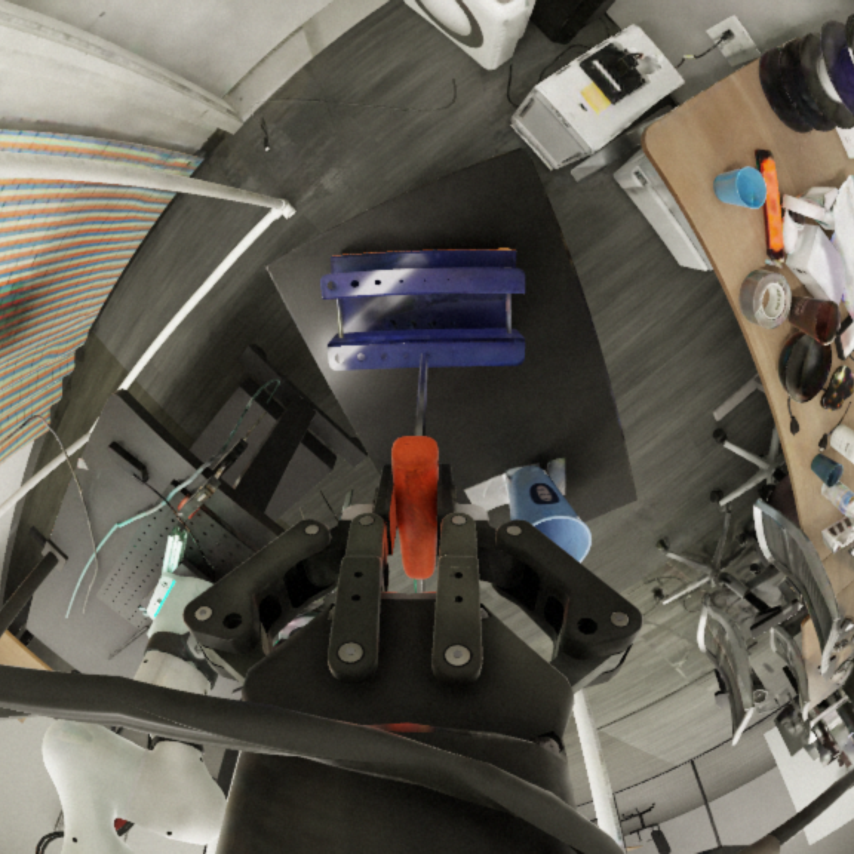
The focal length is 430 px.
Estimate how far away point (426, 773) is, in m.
0.038
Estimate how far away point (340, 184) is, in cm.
122.3
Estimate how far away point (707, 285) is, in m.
1.350
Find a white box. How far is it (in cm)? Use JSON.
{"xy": [819, 252], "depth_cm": 56.5}
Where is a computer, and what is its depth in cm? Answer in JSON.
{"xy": [546, 120], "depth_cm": 93.5}
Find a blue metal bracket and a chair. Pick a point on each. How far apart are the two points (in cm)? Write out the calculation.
Blue metal bracket: at (447, 326), depth ≈ 47.2 cm
Chair: at (727, 607), depth ≈ 145.2 cm
Difference across the image ≈ 155.6 cm
Depth difference = 145.2 - 47.2 = 98.0 cm
Straight-line distance = sqrt(difference across the image^2 + depth difference^2) = sqrt(155.6^2 + 98.0^2) = 183.9 cm
